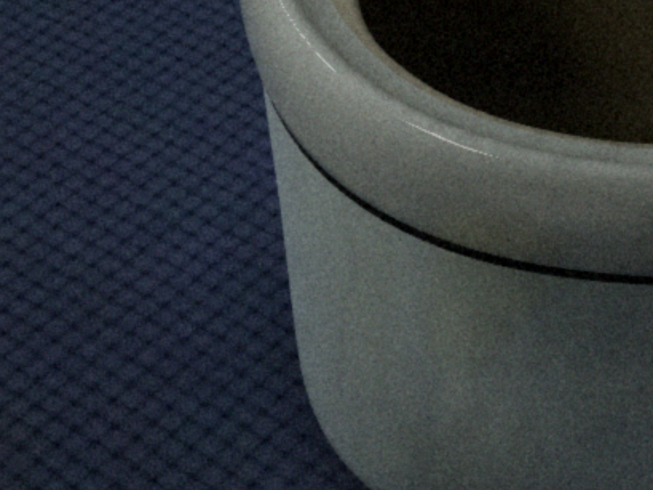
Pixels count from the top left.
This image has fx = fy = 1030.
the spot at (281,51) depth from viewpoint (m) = 0.113
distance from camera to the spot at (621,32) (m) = 0.252
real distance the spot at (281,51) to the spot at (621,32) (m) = 0.162
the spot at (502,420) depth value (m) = 0.155
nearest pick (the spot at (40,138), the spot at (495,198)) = spot at (495,198)
